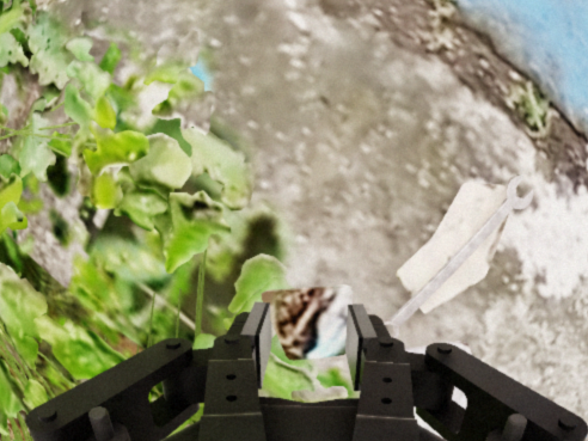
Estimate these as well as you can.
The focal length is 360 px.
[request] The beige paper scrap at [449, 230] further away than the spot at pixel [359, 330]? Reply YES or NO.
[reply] YES
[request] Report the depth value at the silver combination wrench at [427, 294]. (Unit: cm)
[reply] I'd say 21.8 cm.
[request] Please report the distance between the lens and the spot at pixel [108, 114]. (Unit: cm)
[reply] Estimated at 16.5 cm.
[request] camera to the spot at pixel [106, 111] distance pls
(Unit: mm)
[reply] Looks like 164 mm.
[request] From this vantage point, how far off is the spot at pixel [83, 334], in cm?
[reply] The depth is 13.3 cm.
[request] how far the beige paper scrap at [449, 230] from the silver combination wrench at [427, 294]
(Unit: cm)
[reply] 4.4 cm
